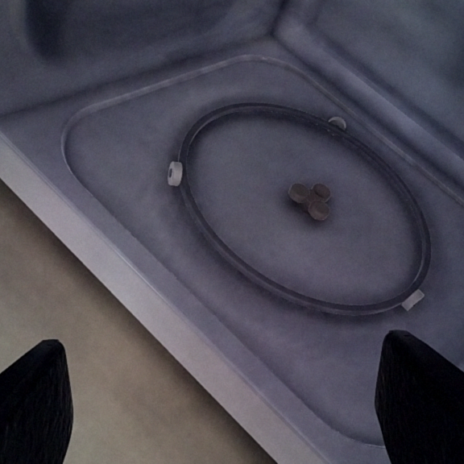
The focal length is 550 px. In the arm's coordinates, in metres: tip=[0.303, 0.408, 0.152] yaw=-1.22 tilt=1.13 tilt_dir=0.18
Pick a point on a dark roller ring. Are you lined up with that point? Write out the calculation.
Dark roller ring: at (412, 297)
Spot straight below the gripper: below the image
Gap right in the image ≈ 0.149 m
Gap up in the image ≈ 0.116 m
Image right, in the arm's axes = (cos(yaw), sin(yaw)) = (cos(-1.22), sin(-1.22)) = (0.344, -0.939)
Image up, in the arm's axes = (-sin(yaw), cos(yaw)) = (0.939, 0.344)
Move = gap right * image right + gap up * image up = 0.149 * (0.344, -0.939) + 0.116 * (0.939, 0.344) = (0.160, -0.100) m
Target = tip + move = (0.303, 0.408) + (0.160, -0.100) = (0.463, 0.308) m
Distance to move = sqrt(0.160^2 + (-0.100)^2) = 0.189 m
Lined up (within 0.02 m)? 0.189 >= 0.02, so no
